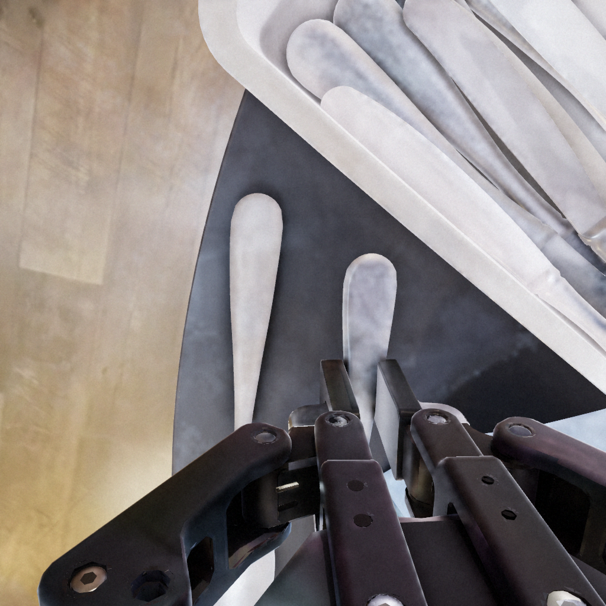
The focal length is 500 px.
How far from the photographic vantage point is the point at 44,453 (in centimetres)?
103.2

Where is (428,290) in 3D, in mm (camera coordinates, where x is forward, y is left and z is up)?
(204, -51, 5)

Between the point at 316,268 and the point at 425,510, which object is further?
the point at 316,268

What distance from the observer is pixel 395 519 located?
0.280 feet

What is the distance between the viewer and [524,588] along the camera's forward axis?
0.07 meters

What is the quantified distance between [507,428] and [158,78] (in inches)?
34.41

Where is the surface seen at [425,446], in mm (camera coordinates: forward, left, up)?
(115, -28, -33)

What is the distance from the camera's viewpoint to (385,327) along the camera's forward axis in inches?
6.34

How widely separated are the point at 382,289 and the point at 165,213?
0.81 meters

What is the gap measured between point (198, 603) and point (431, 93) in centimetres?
16.3

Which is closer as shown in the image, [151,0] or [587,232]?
[587,232]

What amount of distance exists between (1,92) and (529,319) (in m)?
0.95

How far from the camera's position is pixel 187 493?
9.7 centimetres

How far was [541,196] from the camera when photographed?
0.614 ft

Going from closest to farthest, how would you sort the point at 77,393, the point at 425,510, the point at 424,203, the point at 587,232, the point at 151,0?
the point at 425,510, the point at 424,203, the point at 587,232, the point at 151,0, the point at 77,393

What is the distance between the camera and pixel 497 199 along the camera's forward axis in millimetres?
183

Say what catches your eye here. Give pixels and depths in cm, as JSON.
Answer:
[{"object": "knife", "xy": [493, 93], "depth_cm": 16.8}]

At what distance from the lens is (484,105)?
170 mm
